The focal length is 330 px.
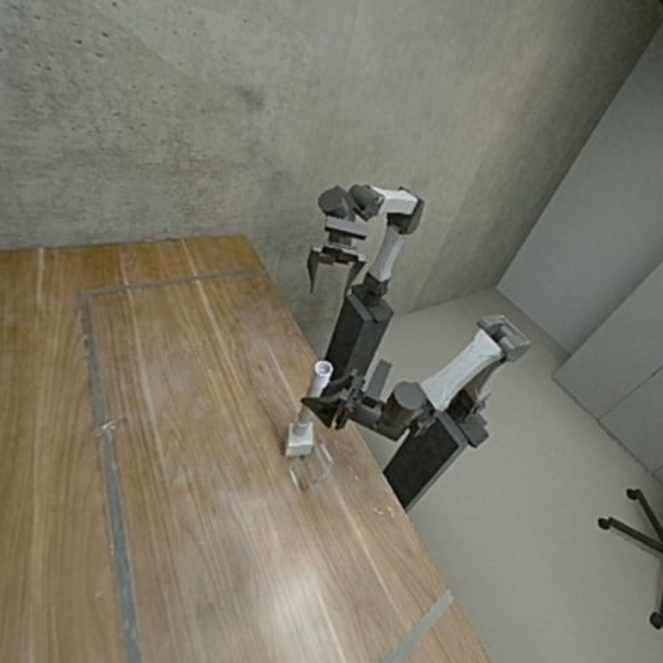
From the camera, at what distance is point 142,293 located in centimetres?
109.8

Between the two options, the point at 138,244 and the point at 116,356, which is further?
the point at 138,244

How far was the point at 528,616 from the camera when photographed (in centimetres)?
149.5

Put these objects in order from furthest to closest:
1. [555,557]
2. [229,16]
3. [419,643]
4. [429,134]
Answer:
1. [555,557]
2. [429,134]
3. [229,16]
4. [419,643]

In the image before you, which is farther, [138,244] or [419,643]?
[138,244]

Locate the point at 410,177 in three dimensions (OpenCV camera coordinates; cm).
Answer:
(41.5, -80.9, 150.2)

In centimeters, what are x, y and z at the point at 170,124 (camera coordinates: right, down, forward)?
(-45.2, -62.8, 98.7)

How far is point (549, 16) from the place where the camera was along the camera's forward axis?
1.083 meters

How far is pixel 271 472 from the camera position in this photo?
83.8 cm

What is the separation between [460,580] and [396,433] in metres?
1.300

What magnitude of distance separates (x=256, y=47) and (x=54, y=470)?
3.627ft

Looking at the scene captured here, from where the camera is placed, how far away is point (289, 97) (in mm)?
1025

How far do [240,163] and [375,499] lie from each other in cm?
109.8

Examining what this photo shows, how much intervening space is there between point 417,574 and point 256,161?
125.2 cm

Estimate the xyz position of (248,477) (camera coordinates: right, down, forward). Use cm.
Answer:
(-14.5, 27.8, 82.6)

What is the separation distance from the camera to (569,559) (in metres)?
1.638

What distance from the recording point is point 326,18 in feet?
2.866

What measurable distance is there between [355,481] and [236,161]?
1.049m

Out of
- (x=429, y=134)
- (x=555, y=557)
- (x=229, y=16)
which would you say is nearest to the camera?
(x=229, y=16)

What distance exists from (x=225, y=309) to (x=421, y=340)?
1.657 m

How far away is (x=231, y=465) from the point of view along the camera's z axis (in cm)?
83.7

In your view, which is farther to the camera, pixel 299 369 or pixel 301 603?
pixel 299 369

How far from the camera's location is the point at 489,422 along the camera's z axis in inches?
81.18
